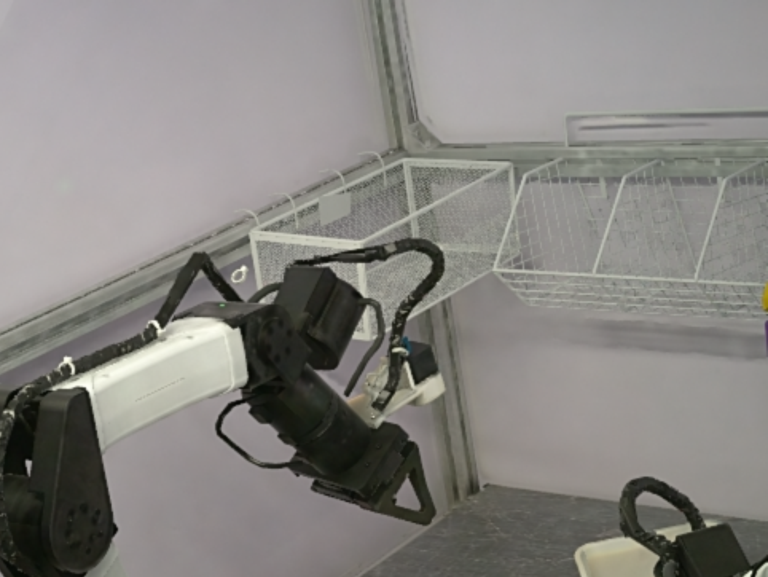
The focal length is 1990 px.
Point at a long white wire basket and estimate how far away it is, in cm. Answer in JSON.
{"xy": [749, 284], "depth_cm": 177.0}
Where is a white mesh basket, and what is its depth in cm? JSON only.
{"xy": [332, 212], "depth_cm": 204.5}
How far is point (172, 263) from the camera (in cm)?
188.6
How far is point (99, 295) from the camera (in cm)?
182.0
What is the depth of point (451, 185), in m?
2.10
